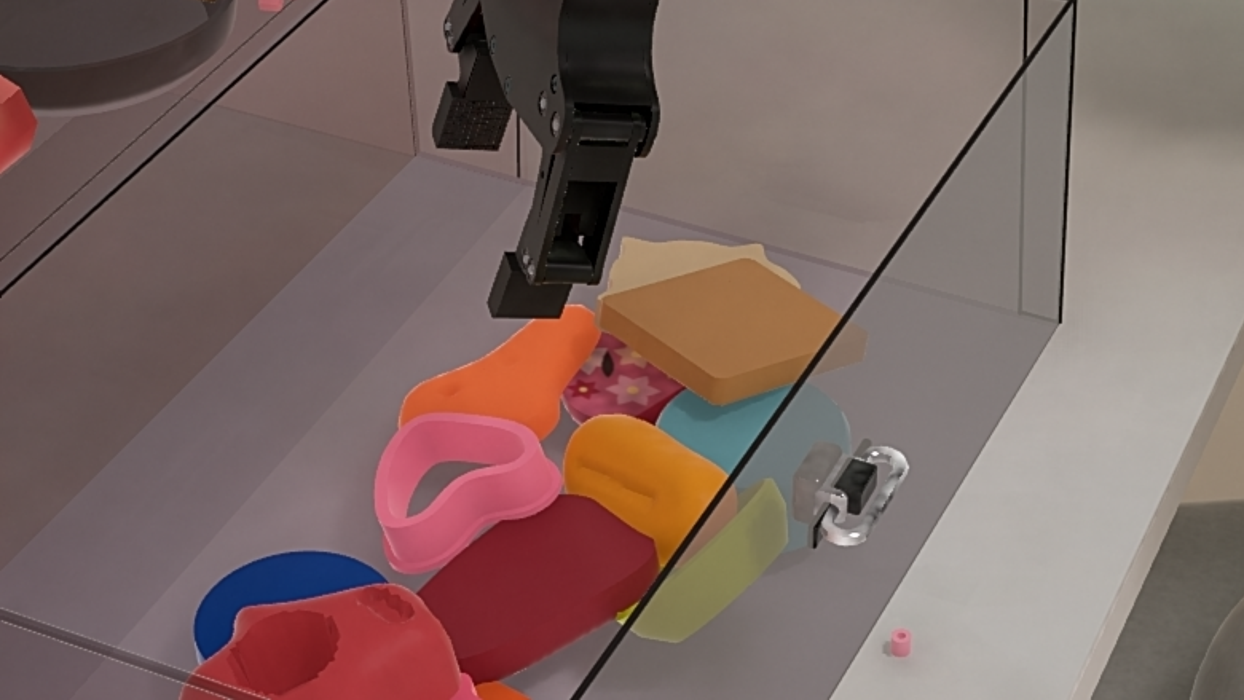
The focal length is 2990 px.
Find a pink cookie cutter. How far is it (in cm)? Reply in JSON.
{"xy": [417, 539], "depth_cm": 76.3}
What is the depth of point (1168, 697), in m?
1.262
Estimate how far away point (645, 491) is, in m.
0.763
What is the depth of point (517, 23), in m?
0.747
